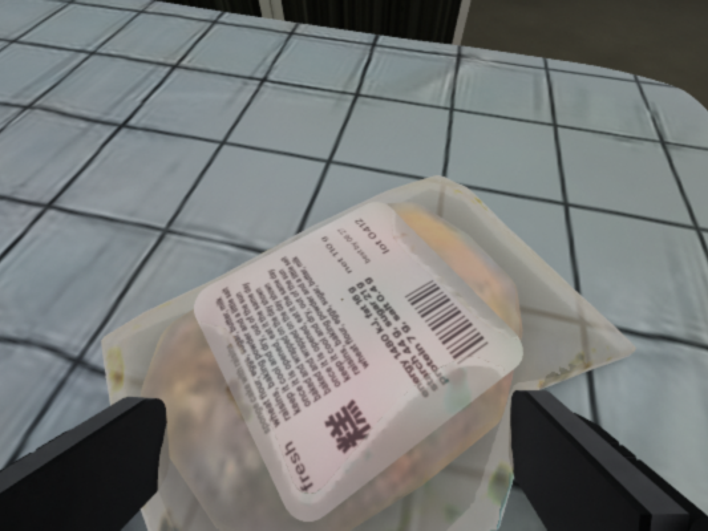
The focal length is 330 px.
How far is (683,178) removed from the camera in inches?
6.17

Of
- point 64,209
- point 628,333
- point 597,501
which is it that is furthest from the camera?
point 64,209

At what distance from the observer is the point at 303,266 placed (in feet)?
0.316

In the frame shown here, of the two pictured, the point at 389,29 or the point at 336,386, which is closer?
the point at 336,386

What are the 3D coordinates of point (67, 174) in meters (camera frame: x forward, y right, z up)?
(0.160, -0.134, 0.043)

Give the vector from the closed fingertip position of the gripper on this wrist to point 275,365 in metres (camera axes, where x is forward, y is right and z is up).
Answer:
(-0.006, -0.016, 0.014)

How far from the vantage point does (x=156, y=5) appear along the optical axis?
0.831 feet

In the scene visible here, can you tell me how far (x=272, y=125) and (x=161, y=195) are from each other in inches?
2.63

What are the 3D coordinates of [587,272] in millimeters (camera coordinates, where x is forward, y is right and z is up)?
(130, 94, -3)

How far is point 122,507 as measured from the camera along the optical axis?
0.068 m

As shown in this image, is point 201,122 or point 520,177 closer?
point 520,177

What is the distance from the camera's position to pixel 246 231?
0.142 metres

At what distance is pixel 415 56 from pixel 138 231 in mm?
194

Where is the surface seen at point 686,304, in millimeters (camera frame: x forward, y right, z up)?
(122, 126, -15)

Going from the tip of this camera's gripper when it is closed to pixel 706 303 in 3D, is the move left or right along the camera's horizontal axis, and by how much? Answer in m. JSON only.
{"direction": "right", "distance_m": 0.138}

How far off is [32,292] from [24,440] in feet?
0.176

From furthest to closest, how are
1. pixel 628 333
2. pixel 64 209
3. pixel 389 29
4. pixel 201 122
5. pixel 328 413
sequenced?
pixel 389 29 > pixel 201 122 > pixel 64 209 > pixel 628 333 > pixel 328 413

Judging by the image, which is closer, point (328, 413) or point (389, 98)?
point (328, 413)

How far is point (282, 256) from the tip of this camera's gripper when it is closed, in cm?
4.7

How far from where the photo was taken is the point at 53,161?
0.541ft

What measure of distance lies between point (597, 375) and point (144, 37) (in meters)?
0.316

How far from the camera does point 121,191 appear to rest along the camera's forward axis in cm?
15.4

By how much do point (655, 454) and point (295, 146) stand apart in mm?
183

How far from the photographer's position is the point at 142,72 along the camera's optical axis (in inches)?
8.10

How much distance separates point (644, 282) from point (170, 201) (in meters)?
0.201

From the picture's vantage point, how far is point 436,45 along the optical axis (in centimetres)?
22.3

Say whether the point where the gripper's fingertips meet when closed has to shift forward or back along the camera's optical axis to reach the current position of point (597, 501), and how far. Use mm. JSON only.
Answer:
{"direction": "back", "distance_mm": 38}
